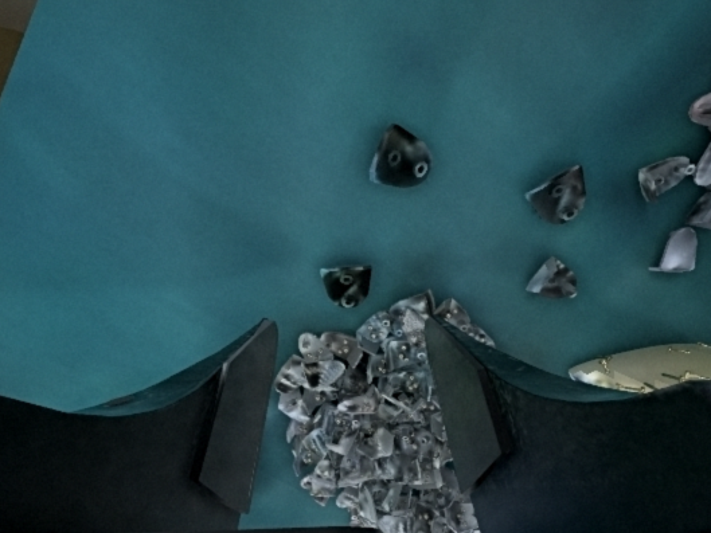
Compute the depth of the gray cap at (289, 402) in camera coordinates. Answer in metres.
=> roughly 0.23 metres
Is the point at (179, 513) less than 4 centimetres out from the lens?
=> nope
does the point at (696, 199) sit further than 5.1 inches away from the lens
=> yep
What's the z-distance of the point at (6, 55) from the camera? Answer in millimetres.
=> roughly 568 millimetres
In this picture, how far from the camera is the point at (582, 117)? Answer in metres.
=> roughly 0.17 metres
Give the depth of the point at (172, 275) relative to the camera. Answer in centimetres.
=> roughly 20 centimetres
